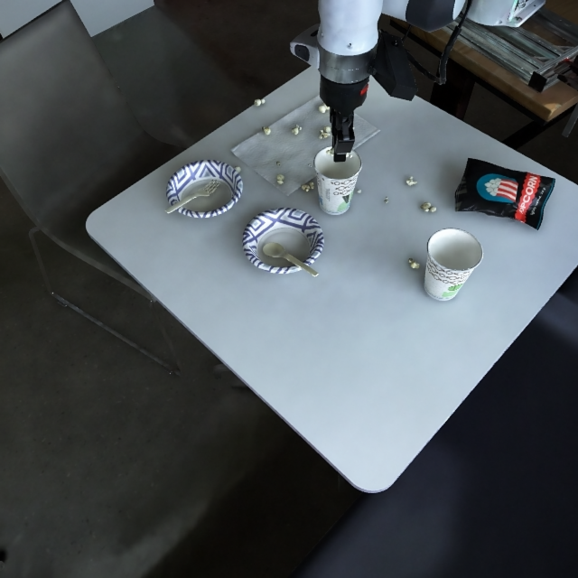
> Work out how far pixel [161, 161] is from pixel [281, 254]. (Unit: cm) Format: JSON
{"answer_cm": 76.9}
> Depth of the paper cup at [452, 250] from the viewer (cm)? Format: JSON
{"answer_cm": 95.3}
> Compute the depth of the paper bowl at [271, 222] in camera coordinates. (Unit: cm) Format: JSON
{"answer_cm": 105.4}
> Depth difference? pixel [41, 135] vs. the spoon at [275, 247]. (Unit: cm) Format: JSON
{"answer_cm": 38.0}
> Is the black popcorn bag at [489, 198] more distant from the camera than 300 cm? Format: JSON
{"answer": false}
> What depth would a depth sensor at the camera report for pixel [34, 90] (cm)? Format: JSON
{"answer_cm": 137.1}
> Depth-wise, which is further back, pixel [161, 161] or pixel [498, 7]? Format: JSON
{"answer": "pixel [161, 161]"}
